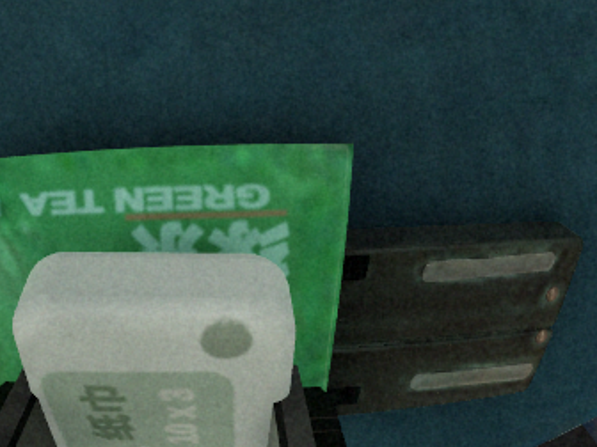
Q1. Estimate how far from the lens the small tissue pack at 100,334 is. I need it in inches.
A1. 3.4 in

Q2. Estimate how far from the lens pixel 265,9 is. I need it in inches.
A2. 5.1 in

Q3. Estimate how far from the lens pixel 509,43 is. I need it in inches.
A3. 5.6 in

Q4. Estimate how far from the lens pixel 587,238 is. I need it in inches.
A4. 6.7 in

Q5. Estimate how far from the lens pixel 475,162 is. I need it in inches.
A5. 6.0 in

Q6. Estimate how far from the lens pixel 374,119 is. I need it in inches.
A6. 5.7 in

